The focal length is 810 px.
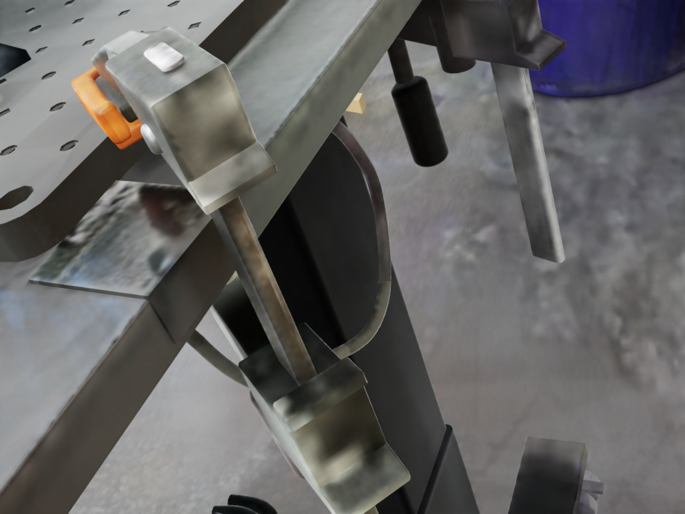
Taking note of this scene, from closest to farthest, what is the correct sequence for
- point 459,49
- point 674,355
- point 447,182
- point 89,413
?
point 89,413 → point 459,49 → point 674,355 → point 447,182

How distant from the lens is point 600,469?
3.495ft

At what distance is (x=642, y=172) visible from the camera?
152.4 centimetres

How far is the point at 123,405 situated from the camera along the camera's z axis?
0.178m

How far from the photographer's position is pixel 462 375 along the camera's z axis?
1.267 metres

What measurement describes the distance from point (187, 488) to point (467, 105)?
43.88 inches

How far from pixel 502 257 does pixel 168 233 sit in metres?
1.296

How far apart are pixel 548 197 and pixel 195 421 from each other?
1048mm

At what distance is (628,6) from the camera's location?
5.379 ft

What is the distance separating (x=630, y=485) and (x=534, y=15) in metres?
0.820

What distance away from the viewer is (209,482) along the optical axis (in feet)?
4.113

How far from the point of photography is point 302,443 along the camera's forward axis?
0.217 metres

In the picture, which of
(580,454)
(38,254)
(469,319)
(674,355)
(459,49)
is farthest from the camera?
(469,319)

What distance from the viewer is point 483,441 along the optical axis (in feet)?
3.796

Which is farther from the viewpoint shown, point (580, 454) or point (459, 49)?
point (580, 454)

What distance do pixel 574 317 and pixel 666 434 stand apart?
0.858 ft

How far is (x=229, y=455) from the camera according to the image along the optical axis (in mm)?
1284

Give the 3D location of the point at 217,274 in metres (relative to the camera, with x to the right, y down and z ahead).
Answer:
(-0.031, 0.004, 0.205)

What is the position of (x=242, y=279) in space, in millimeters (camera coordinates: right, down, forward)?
(-26, 6, 213)

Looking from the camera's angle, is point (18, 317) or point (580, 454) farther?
point (580, 454)

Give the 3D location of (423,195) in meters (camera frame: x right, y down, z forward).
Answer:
(0.168, -0.127, 1.686)

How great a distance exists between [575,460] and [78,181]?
81.6 cm

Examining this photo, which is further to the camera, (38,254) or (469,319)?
(469,319)
